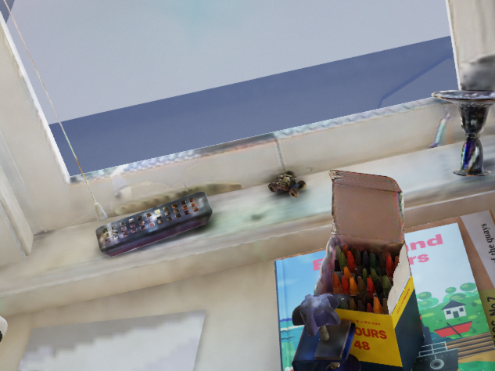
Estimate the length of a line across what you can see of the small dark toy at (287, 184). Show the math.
Physical span ≈ 3.6 cm
Edges: (275, 182), (304, 189)
Apparent span = sqrt((304 - 275)^2 + (189 - 182)^2) = 30 px
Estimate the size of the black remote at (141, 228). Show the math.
Physical span ≈ 13.5 cm
Edges: (98, 244), (210, 205)
Apparent span = sqrt((210 - 98)^2 + (244 - 205)^2) = 119 px
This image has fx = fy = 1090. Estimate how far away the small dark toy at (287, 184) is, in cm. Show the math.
Depth = focal length * physical span / apparent span = 1090 * 3.6 / 30 = 130.8 cm
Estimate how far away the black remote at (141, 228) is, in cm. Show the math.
Depth = focal length * physical span / apparent span = 1090 * 13.5 / 119 = 123.7 cm
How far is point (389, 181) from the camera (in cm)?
94.9
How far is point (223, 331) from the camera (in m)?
1.223
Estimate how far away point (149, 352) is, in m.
1.219
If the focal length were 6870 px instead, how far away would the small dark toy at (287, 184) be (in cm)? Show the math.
Depth = focal length * physical span / apparent span = 6870 * 3.6 / 30 = 824.4 cm
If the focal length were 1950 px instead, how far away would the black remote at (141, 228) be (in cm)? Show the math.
Depth = focal length * physical span / apparent span = 1950 * 13.5 / 119 = 221.2 cm
